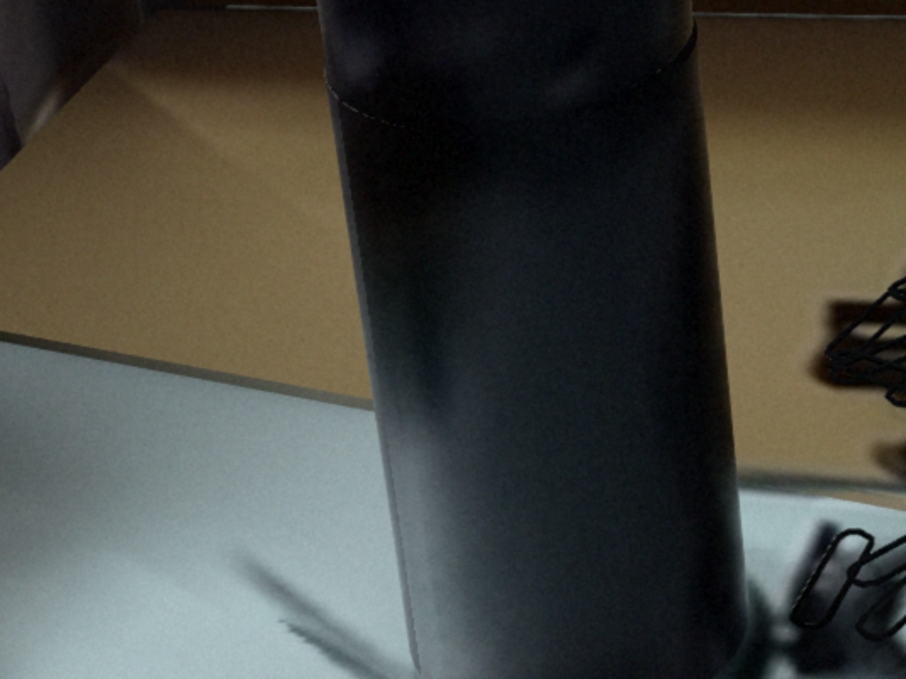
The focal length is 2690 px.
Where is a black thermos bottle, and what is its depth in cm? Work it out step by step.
Location: (565, 269)
Edges: (375, 411), (726, 359)
Size in the image = √((726 - 375)² + (411 - 359)²) = 355 px
True size ≈ 5.8 cm
Distance from the camera = focal length × true size / size in the image = 2690 × 5.8 / 355 = 43.9 cm
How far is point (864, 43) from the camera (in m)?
0.662
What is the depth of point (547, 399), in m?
0.422
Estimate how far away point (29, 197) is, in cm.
64.7
